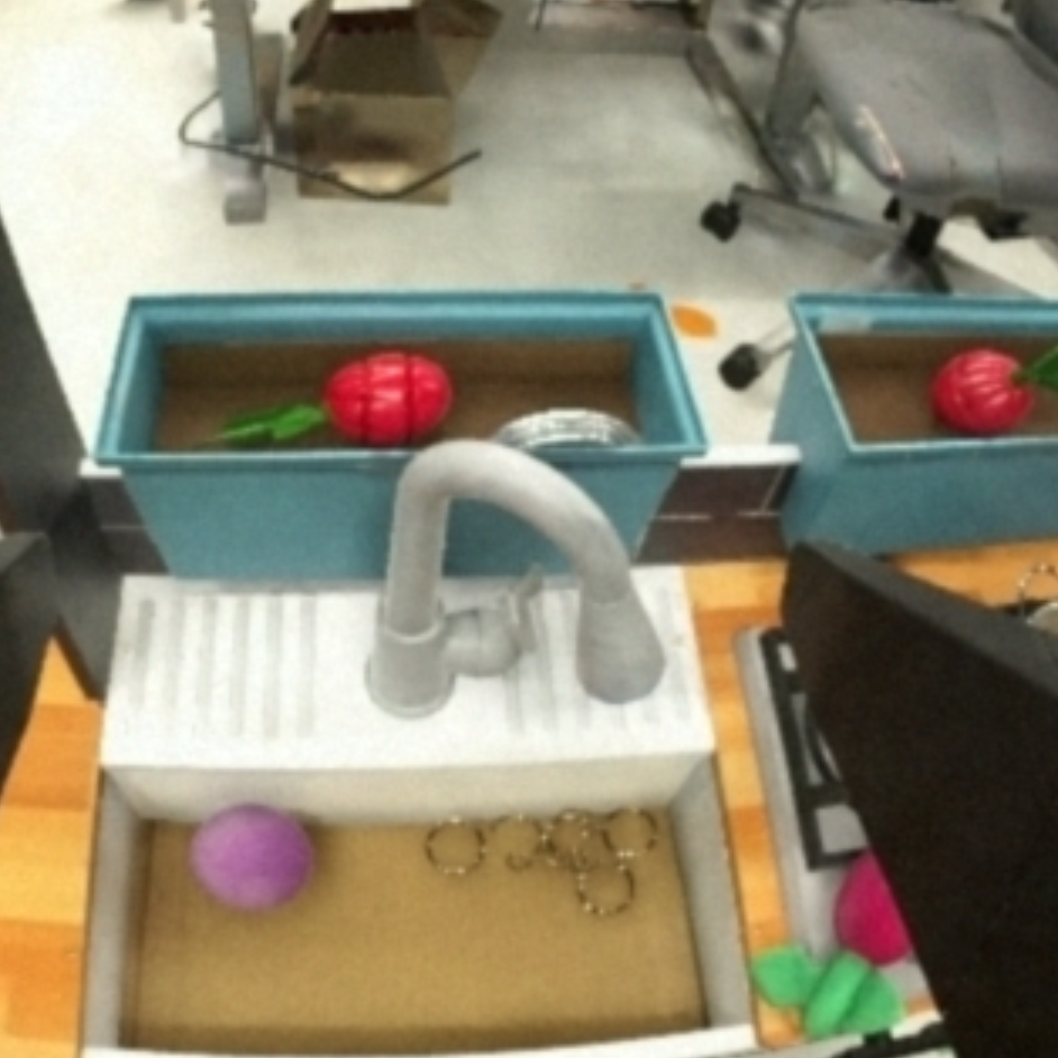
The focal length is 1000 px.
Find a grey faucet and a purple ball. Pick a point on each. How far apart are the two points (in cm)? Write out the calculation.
Grey faucet: at (399, 678), depth ~ 48.0 cm
Purple ball: at (261, 870), depth ~ 49.3 cm
Offset across the image ~ 13.6 cm
Depth offset = 49.3 - 48.0 = 1.3 cm
Distance = sqrt(offset across the image**2 + depth offset**2) = sqrt(13.6**2 + 1.3**2) = 13.7 cm
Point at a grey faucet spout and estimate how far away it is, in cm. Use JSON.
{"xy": [625, 675], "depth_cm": 36.6}
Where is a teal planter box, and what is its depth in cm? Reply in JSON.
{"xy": [827, 500], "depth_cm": 45.9}
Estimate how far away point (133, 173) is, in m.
1.781
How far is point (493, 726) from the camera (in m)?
0.503
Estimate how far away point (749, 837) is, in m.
0.460
